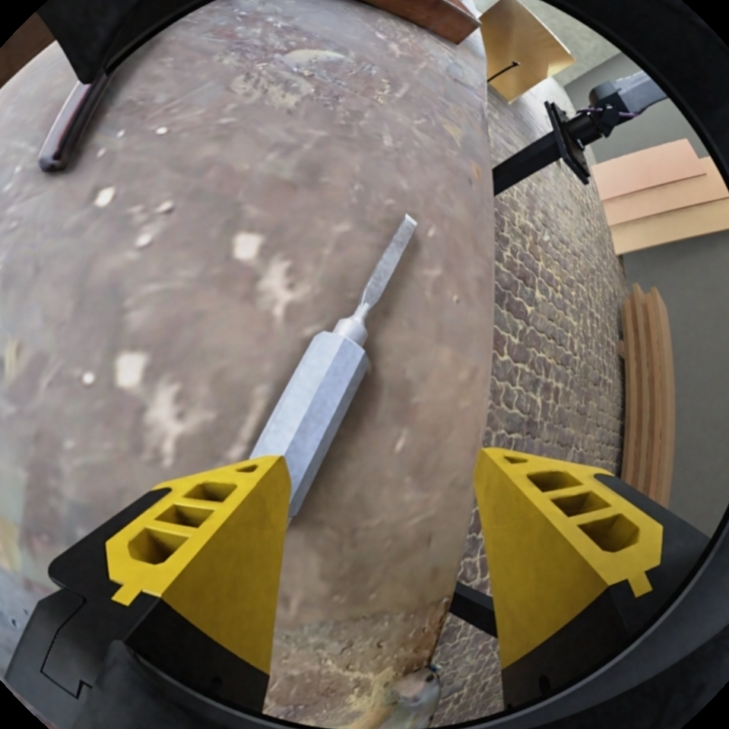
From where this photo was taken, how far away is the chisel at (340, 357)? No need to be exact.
15 cm
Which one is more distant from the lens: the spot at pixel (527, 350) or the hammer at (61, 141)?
the spot at pixel (527, 350)
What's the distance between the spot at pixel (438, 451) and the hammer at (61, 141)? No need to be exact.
31 cm
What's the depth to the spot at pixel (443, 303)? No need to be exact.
23 cm
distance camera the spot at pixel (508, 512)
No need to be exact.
7 cm
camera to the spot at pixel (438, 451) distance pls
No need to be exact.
21 cm
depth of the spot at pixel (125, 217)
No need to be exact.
13 cm
